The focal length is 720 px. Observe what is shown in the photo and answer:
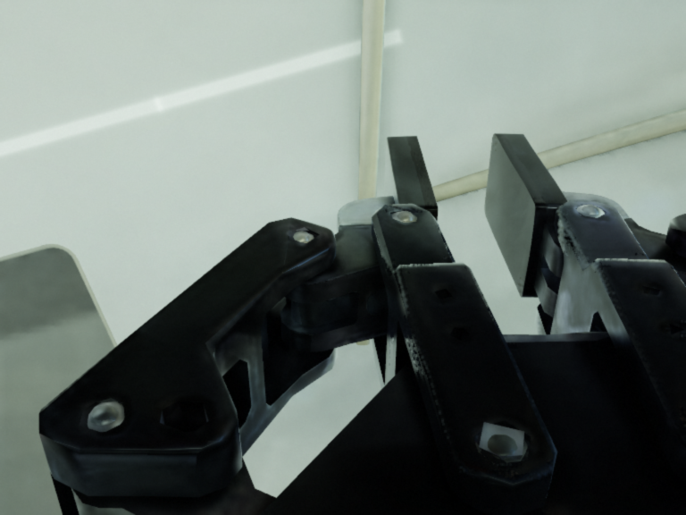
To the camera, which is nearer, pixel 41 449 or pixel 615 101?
pixel 615 101

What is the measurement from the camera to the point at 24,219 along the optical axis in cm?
23.1

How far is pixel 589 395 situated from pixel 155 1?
0.172 m

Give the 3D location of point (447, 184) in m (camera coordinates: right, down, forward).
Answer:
(0.034, -0.024, 0.234)

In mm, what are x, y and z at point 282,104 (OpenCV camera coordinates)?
(-19, -48, 223)

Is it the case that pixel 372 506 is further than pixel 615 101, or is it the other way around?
pixel 615 101

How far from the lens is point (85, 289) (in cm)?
42.3

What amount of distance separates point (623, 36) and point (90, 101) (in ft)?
0.545

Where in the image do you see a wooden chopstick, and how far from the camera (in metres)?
(372, 151), 0.228 metres

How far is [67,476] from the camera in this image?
8.5 cm

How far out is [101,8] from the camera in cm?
20.8

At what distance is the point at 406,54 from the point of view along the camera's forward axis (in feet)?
0.722

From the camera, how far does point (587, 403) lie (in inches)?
3.57

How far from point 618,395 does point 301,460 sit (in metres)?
0.202

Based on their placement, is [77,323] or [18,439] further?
[18,439]

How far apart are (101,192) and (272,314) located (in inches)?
4.74

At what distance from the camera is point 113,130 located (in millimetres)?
222

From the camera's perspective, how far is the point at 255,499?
8.6 centimetres
